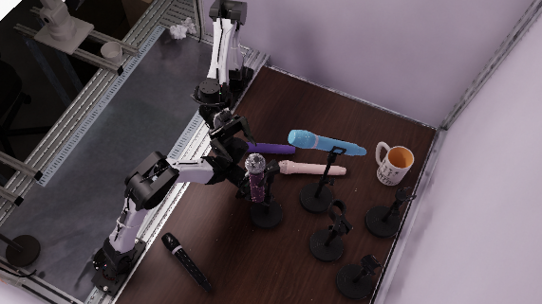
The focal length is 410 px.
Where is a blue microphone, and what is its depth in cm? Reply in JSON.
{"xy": [296, 139], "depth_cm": 102.1}
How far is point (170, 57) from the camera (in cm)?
166.8
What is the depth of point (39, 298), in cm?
129.5
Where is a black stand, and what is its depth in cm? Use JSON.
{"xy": [274, 216], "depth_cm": 135.8}
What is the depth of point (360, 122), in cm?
151.3
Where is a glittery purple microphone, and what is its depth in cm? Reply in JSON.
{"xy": [254, 164], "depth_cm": 99.6}
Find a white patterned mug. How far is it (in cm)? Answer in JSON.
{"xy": [386, 175], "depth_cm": 136.1}
